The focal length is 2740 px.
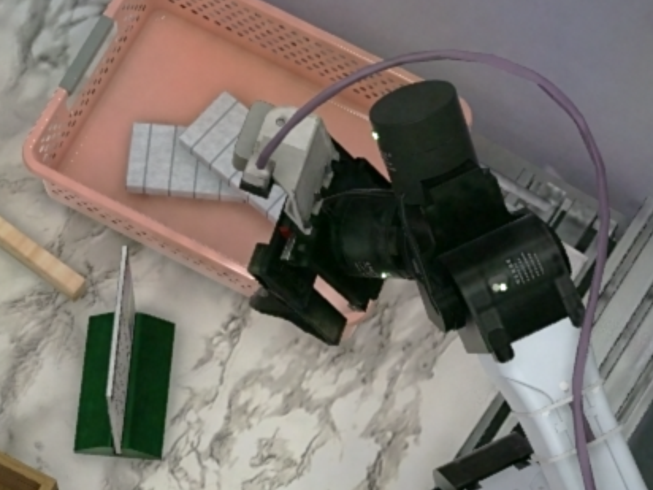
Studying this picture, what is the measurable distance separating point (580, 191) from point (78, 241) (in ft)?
1.38

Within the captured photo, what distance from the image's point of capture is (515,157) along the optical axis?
2.27 metres

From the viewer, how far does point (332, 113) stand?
221.4cm

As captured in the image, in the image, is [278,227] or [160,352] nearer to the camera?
[278,227]

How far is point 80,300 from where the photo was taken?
2.15 metres

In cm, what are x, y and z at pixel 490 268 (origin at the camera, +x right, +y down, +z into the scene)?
(9.8, 1.4, 163.4)

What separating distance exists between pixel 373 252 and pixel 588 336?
0.17 m

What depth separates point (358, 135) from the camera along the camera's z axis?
2.21 meters

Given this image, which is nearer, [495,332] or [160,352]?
[495,332]

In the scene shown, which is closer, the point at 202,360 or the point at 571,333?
the point at 571,333

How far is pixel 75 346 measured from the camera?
7.020 feet

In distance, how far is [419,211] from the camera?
67.56 inches

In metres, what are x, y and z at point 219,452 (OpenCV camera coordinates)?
(-0.083, 0.160, 2.112)

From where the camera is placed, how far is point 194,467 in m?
2.11

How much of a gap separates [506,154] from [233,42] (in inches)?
9.74

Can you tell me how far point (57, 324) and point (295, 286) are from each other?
0.43m

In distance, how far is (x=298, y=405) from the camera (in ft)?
6.98
